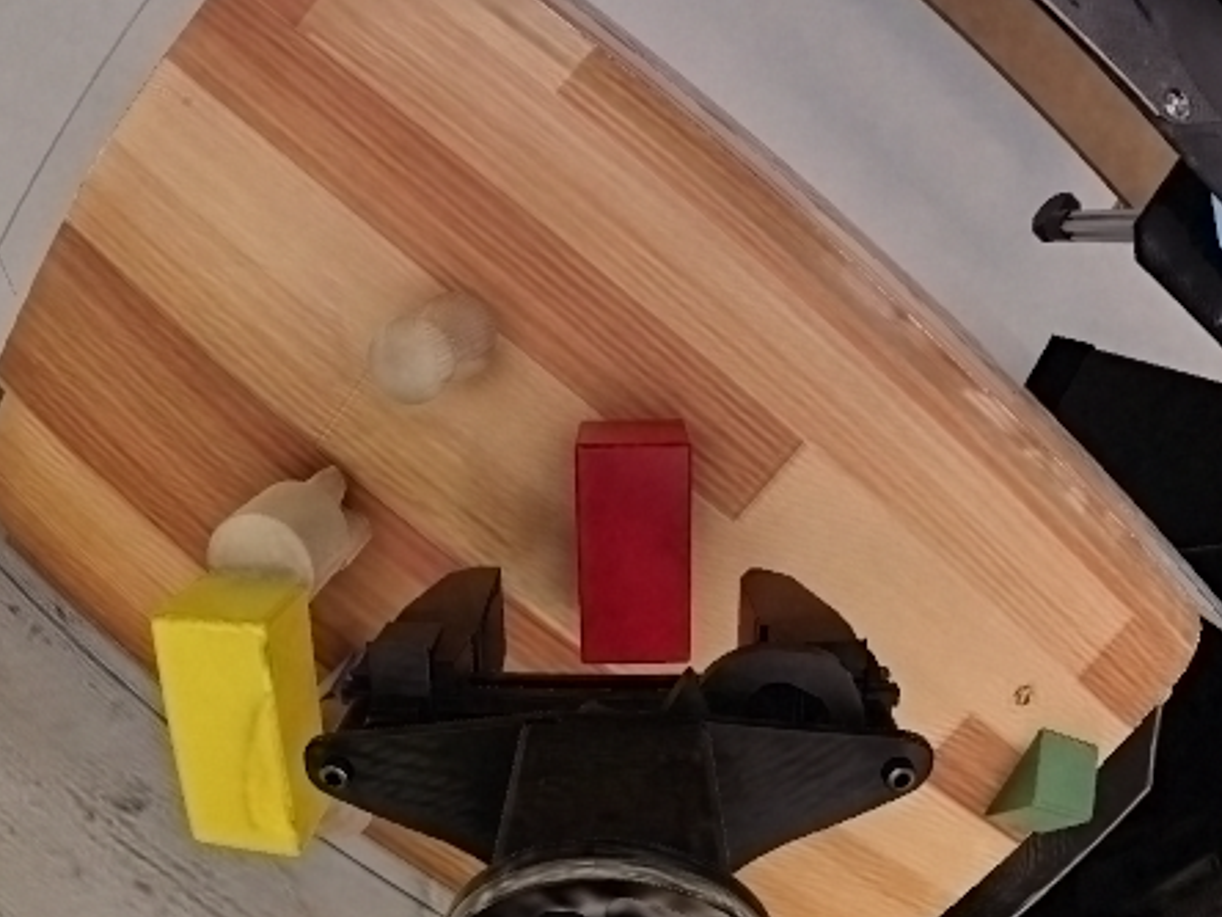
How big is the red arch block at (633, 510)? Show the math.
Actual span ≈ 6.5 cm
Edge pixels: (633, 419), (633, 662)
Span in pixels = 662 - 419 = 243 px
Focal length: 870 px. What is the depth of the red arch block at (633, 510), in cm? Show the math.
Depth = focal length * actual span / span in pixels = 870 * 6.5 / 243 = 23.3 cm
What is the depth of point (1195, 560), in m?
0.430
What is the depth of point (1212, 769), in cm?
33.4
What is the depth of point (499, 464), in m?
0.245
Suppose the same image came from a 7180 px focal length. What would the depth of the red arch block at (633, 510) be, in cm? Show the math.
Depth = focal length * actual span / span in pixels = 7180 * 6.5 / 243 = 192.1 cm
